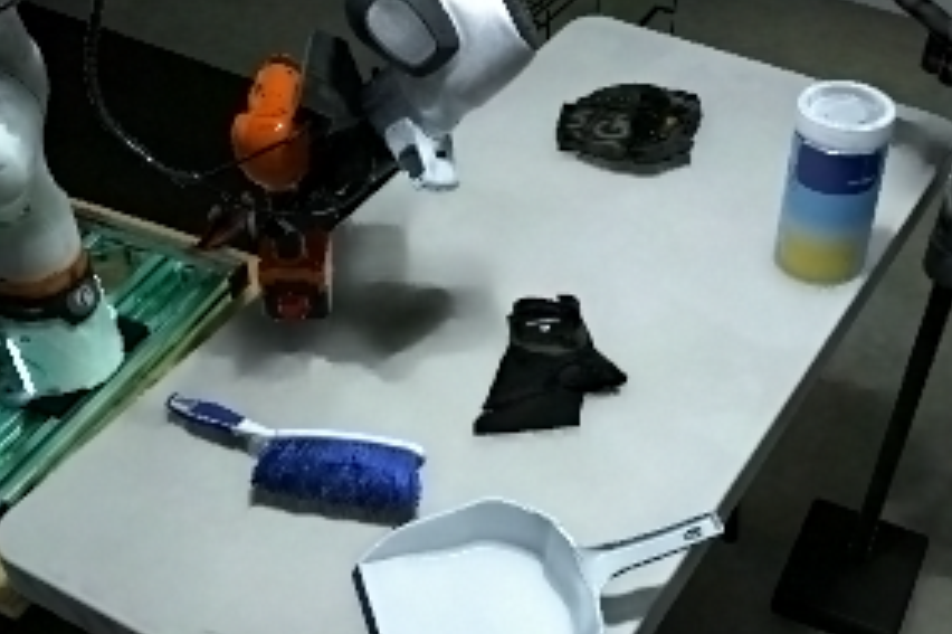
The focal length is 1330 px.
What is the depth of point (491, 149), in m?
1.766
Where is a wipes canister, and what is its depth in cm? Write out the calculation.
Location: (819, 233)
Edges: (781, 203), (874, 219)
Size in pixels = √((874 − 781)² + (219 − 203)²) = 94 px
Actual size ≈ 10.7 cm
Depth = focal length × actual size / size in pixels = 1330 × 10.7 / 94 = 151.4 cm
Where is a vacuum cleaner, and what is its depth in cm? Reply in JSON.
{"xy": [856, 578], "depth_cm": 231.4}
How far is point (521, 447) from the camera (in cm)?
139.2
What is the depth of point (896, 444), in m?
2.079
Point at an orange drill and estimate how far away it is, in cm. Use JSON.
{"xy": [283, 270], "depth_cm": 142.7}
